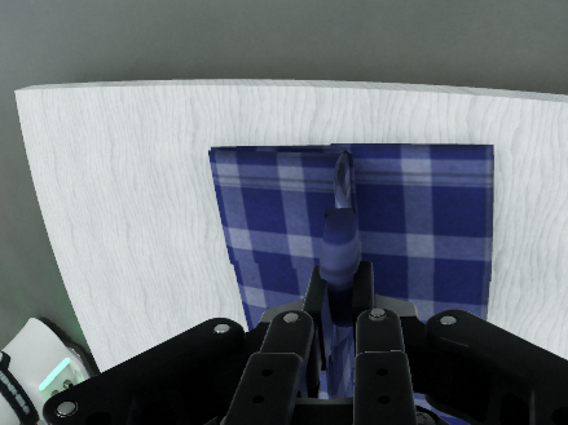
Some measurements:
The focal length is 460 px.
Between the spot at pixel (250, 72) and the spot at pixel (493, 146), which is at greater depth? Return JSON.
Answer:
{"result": "spot at pixel (250, 72)"}
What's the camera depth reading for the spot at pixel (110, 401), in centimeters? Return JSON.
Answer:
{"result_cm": 9.3}
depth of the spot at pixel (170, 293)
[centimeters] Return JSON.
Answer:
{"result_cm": 34.7}
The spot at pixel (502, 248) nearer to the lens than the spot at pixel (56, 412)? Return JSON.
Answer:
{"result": false}
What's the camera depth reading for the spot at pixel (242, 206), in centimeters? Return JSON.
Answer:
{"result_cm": 26.2}
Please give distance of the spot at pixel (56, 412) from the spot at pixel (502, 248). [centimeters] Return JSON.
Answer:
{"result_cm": 20.3}
